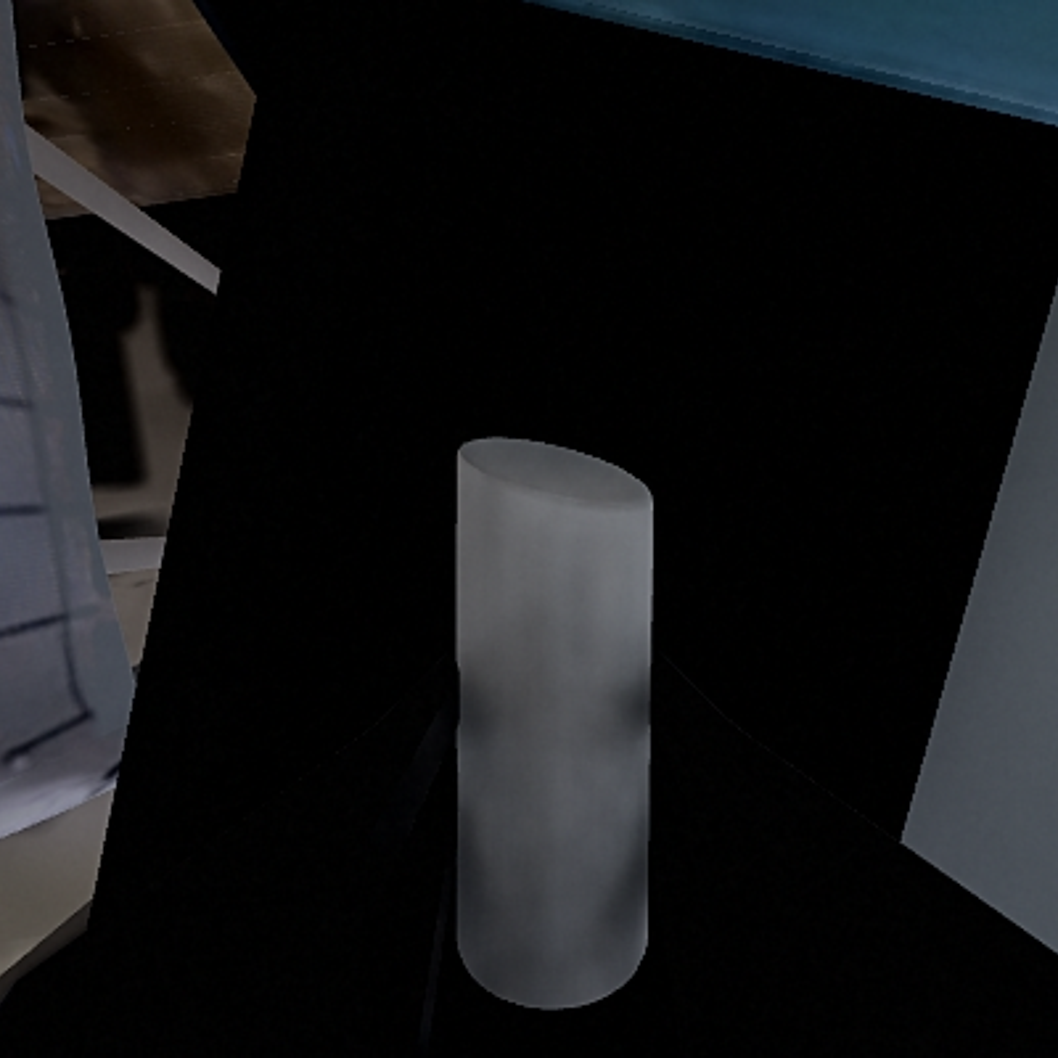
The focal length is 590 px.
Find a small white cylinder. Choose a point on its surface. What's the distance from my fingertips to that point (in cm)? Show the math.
Where the fingertips would meet: pixel (555, 669), depth ~ 11.5 cm
Small white cylinder: pixel (527, 908), depth ~ 8.9 cm
Ahead = object depth - fingertip depth = 8.9 - 11.5 = -2.6 cm
Right of the fingertips ~ -0.4 cm
Down from the fingertips ~ 3.0 cm
Total distance = sqrt(ahead**2 + right**2 + down**2) = sqrt((-2.6)**2 + (-0.4)**2 + 3.0**2) = 4.0 cm
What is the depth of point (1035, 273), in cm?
9.7
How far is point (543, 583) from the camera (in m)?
0.087
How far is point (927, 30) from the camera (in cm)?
7.3
